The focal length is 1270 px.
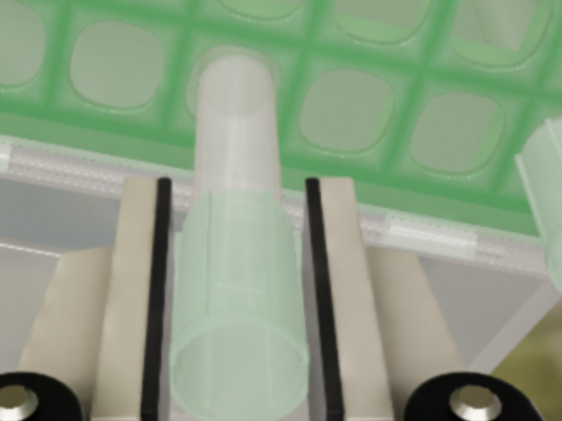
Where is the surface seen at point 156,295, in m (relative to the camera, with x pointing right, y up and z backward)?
(-0.012, -0.008, -0.119)

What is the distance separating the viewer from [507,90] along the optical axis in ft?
0.586

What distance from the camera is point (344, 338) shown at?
0.115 meters

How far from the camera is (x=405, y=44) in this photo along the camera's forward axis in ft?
0.570

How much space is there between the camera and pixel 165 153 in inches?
7.19

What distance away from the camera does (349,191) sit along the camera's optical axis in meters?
0.134

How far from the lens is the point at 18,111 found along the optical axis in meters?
0.178

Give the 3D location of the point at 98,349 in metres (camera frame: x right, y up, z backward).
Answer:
(-0.017, -0.013, -0.117)

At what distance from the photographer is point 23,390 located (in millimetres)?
97

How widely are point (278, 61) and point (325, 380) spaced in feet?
0.239

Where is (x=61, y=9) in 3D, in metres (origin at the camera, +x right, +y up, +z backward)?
(-0.029, 0.027, -0.169)

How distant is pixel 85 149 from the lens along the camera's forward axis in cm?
18.2

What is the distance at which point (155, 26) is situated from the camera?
6.73 inches
